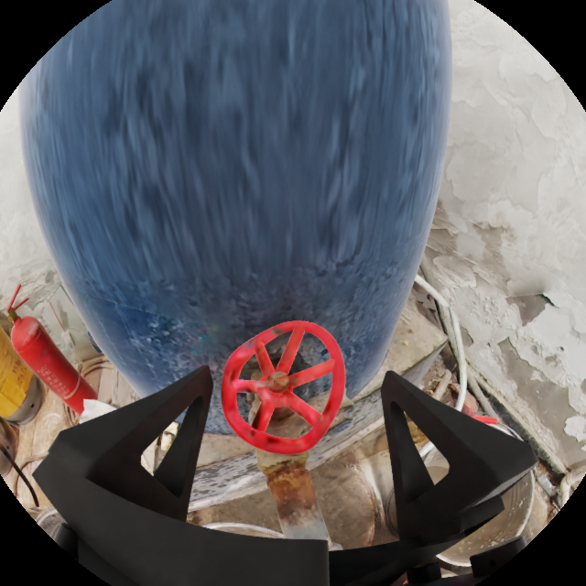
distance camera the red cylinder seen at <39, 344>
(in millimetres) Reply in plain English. Looks like 428 mm.
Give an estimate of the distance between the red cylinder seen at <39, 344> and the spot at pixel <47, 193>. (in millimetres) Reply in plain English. My estimate is 758 mm.
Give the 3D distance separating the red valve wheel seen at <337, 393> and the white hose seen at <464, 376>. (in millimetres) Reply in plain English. Just about 457 mm.
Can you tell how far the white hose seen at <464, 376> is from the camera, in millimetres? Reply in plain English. Around 381 mm.
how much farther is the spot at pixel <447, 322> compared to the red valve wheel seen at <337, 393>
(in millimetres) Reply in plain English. It's 630 mm farther away.
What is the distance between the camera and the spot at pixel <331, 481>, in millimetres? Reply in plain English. Somewhere near 532 mm.
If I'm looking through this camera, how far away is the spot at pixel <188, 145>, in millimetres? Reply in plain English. About 82 mm.
